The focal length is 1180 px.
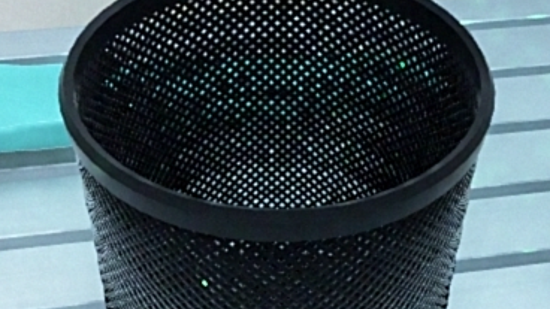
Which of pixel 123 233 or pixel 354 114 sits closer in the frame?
pixel 123 233

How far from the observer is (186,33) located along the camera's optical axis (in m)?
0.272

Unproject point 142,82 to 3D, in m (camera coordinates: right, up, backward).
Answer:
(-0.030, 0.016, -0.270)

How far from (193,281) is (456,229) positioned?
0.181ft

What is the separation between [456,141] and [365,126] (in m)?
0.034

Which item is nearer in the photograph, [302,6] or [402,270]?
[402,270]

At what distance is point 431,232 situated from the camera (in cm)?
22.4

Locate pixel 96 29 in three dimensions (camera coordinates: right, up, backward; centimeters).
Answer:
(-3.7, 2.6, -24.7)

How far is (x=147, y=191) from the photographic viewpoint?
20.9cm

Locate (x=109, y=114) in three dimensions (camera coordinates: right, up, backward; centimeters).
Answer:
(-3.6, 0.9, -26.3)

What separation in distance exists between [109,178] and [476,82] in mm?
78

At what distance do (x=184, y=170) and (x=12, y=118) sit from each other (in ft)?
0.273

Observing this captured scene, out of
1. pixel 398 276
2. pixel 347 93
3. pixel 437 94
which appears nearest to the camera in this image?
pixel 398 276

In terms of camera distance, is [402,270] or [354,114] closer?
[402,270]

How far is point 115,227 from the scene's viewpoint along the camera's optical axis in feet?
0.743

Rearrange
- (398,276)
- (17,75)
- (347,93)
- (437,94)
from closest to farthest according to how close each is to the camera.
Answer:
(398,276) < (437,94) < (347,93) < (17,75)

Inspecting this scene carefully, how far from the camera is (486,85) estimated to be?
232 millimetres

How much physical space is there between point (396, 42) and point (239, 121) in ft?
0.154

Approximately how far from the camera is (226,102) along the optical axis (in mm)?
288

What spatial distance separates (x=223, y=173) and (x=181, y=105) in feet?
0.088

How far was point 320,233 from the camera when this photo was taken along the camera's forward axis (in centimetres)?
20.7

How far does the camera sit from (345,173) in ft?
0.980

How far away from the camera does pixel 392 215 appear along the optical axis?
21.0cm
